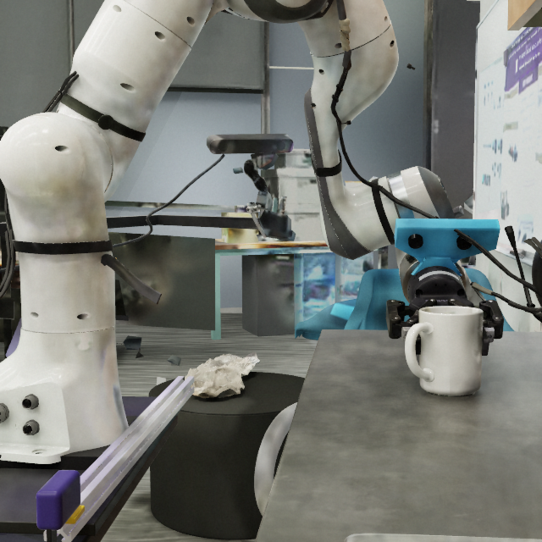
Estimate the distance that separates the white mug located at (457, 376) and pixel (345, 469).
Roughly 29.0 centimeters.
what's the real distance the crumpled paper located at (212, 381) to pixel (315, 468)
Roughly 216.8 centimeters.
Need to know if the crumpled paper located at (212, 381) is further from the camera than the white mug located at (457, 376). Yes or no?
Yes.
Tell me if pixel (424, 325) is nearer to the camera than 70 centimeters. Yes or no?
No.
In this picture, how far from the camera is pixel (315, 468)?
Roughly 73.1 centimeters.
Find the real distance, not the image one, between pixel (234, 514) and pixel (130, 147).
Roughly 187.7 centimeters.
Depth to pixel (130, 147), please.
Roughly 101.3 centimeters.
